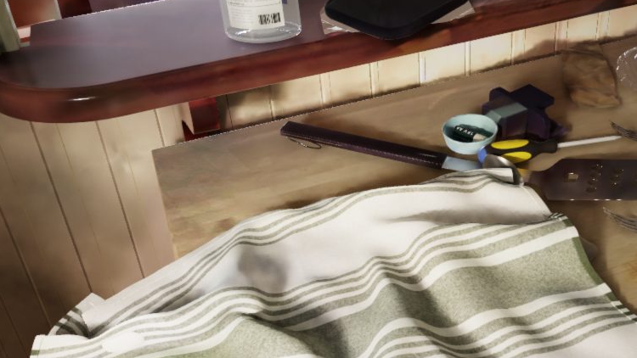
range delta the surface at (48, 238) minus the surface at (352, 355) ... 458 millimetres.
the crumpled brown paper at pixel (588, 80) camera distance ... 1088 millimetres.
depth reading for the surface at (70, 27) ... 1040 millimetres.
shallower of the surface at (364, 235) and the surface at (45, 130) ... The surface at (364, 235).
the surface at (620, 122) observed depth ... 992 millimetres.
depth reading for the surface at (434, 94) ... 1111 millimetres.
